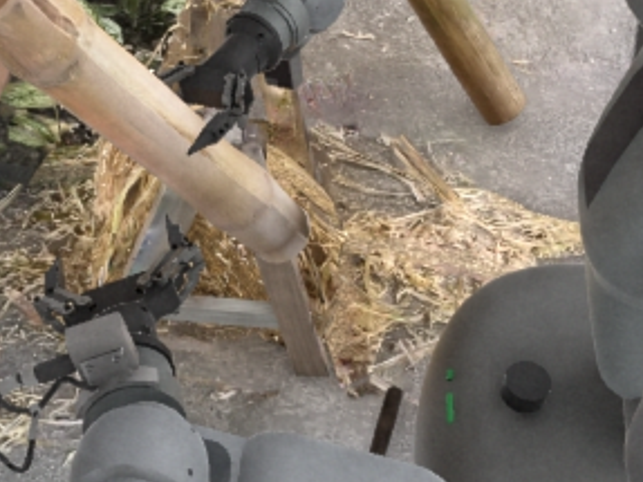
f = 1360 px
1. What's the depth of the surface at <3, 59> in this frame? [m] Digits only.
1.16
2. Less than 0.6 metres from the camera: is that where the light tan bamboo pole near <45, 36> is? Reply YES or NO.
NO
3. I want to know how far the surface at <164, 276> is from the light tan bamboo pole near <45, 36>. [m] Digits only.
0.23
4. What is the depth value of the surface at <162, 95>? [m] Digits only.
1.31
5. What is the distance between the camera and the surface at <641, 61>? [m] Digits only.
1.36
